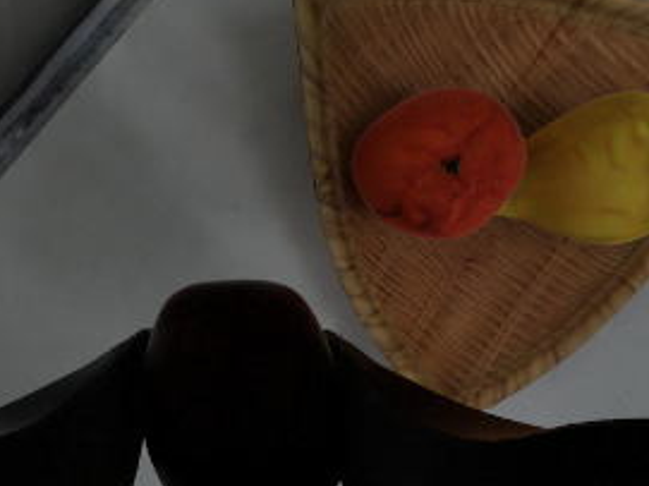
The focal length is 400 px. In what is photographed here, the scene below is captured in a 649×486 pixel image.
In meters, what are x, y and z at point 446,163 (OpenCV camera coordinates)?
(0.042, -0.029, 0.167)

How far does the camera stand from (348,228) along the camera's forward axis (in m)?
0.21

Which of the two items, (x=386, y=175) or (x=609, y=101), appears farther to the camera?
(x=609, y=101)

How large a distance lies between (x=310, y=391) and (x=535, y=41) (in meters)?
0.22

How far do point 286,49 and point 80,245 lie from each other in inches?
6.93

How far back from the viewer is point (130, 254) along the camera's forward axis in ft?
0.75

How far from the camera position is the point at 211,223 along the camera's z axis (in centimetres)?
23.9

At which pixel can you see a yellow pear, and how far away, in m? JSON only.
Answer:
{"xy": [638, 144], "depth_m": 0.189}

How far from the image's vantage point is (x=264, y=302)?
4.13 inches

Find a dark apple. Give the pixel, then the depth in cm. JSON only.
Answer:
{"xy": [238, 477], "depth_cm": 8.9}

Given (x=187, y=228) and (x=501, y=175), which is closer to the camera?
(x=501, y=175)

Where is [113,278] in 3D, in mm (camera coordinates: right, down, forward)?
(-137, 24, 229)

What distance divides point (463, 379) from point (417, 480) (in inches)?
6.91

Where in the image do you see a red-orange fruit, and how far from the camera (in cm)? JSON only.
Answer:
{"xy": [415, 180], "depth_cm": 17.0}

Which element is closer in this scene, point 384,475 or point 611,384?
point 384,475

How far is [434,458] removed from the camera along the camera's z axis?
0.07 metres

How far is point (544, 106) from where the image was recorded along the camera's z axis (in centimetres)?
24.8

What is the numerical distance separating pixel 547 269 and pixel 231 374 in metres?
0.22

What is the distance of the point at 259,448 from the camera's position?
9.2 cm

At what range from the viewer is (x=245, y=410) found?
0.303 feet
